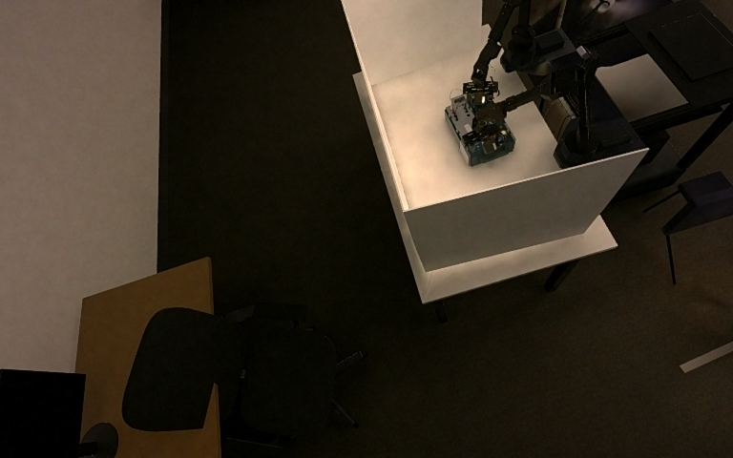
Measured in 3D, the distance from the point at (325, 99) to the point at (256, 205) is 1.06 m.
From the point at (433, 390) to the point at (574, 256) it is 1.09 m.
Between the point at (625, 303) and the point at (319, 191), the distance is 2.03 m.
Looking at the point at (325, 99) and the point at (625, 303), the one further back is the point at (325, 99).
